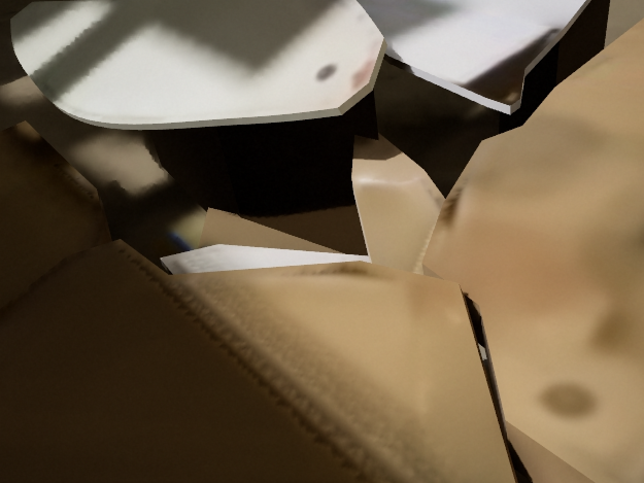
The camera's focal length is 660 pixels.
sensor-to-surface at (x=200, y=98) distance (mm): 232
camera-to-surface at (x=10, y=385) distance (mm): 172
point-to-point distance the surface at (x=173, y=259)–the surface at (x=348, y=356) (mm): 84
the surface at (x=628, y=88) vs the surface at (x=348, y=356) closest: surface at (x=348, y=356)
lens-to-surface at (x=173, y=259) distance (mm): 198
